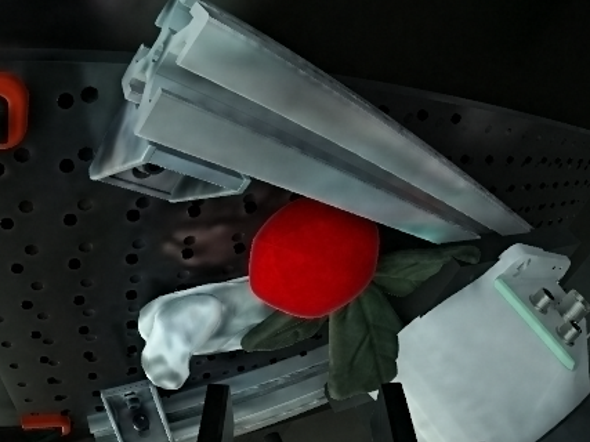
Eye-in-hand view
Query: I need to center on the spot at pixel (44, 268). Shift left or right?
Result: left
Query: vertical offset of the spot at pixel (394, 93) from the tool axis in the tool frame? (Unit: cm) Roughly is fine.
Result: up by 8 cm
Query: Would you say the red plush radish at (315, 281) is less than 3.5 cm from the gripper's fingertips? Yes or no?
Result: no
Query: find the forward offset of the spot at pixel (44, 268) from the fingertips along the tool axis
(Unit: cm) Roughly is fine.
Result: ~6 cm
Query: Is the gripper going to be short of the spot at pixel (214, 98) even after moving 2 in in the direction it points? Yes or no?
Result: no
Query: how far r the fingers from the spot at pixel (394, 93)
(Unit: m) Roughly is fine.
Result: ~0.14 m
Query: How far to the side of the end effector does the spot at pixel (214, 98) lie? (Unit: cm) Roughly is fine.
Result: left by 3 cm
